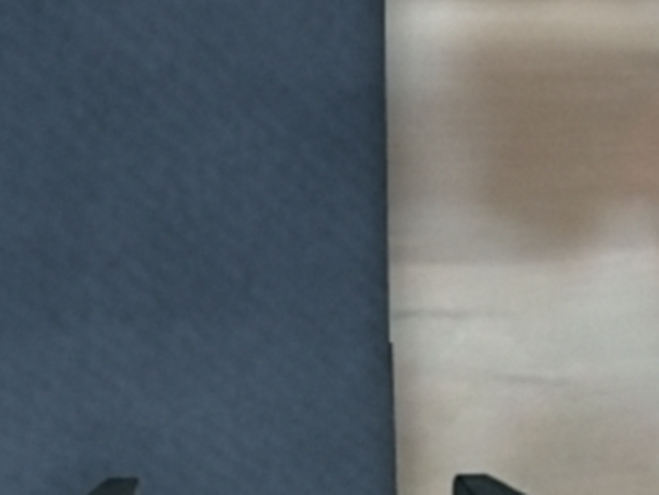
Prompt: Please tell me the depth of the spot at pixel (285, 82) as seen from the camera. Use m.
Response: Around 0.141 m

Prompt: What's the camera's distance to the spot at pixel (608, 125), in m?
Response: Around 0.168 m

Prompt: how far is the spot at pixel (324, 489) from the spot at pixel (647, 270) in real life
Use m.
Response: Around 0.069 m

